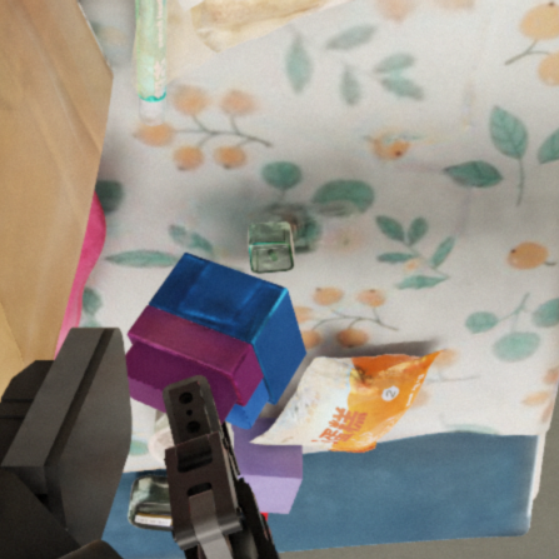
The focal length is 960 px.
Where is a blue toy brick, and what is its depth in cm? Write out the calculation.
Position in the image: (210, 298)
Endpoints: (190, 253), (282, 394)
Span in pixels = sqrt((282 - 190)^2 + (394 - 253)^2) = 168 px
Physical span ≈ 8.9 cm
Distance = focal length * physical span / span in pixels = 960 * 8.9 / 168 = 50.9 cm
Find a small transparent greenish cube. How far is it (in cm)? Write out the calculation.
Position in the image: (264, 255)
Endpoints: (269, 222), (272, 272)
Span in pixels = sqrt((272 - 269)^2 + (272 - 222)^2) = 50 px
Physical span ≈ 2.9 cm
Distance = focal length * physical span / span in pixels = 960 * 2.9 / 50 = 55.7 cm
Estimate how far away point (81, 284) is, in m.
0.537
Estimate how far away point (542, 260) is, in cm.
59.2
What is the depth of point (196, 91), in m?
0.486
